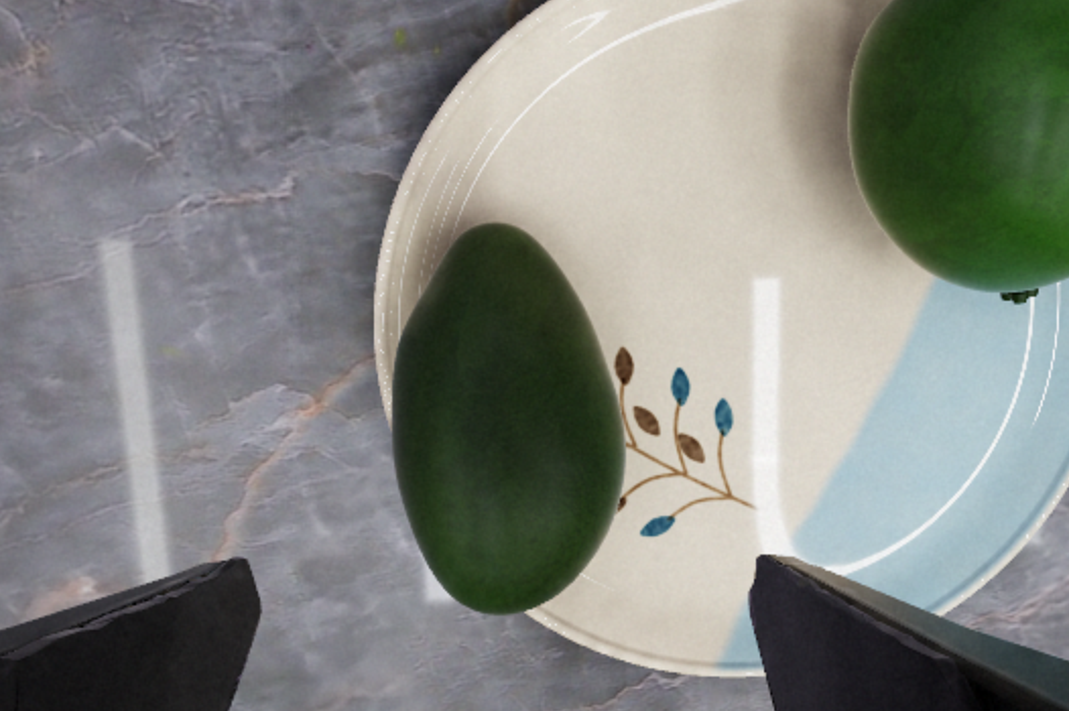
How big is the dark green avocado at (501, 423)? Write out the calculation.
Physical size ~ 8.8 cm
Edges: (445, 254), (558, 594)
Size in pixels = sqrt((558 - 445)**2 + (594 - 254)**2) = 358 px
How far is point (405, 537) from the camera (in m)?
0.235
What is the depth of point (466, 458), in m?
0.161
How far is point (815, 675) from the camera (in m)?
0.086
